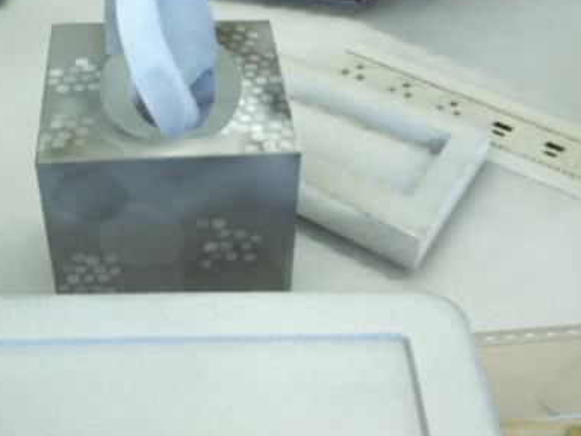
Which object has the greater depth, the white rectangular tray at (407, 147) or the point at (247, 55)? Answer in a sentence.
The white rectangular tray at (407, 147) is more distant.

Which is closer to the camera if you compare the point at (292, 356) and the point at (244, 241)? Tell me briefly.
The point at (292, 356).

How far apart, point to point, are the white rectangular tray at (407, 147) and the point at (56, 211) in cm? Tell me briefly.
Around 26.6cm, point to point.

